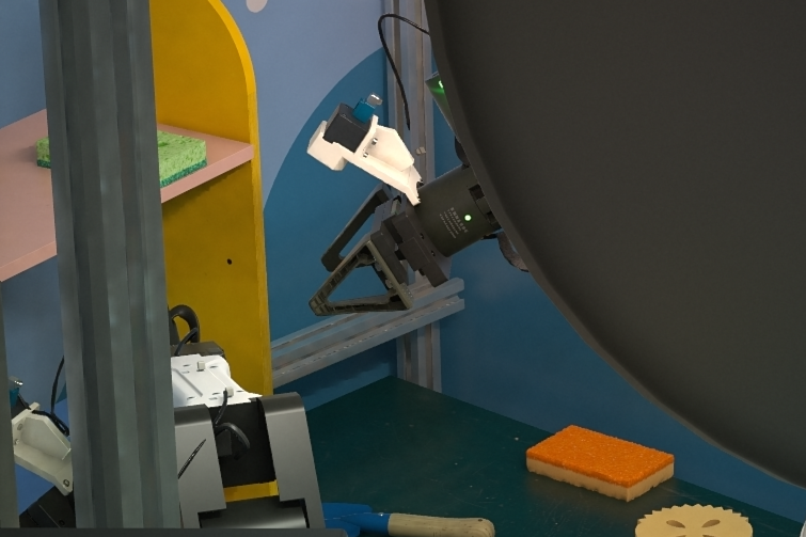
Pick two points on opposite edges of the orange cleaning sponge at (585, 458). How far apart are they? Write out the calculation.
Physical size ≈ 11.9 cm
Edge pixels: (536, 444), (661, 481)
Size in pixels = √((661 − 536)² + (481 − 444)²) = 130 px
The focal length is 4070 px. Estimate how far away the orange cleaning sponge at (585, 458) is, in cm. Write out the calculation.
Depth = focal length × physical size ÷ size in pixels = 4070 × 11.9 ÷ 130 = 372.6 cm
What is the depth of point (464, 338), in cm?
380.9
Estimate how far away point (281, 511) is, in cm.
259.7
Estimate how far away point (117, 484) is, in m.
2.091
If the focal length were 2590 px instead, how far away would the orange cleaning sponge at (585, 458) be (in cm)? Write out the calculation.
Depth = focal length × physical size ÷ size in pixels = 2590 × 11.9 ÷ 130 = 237.1 cm
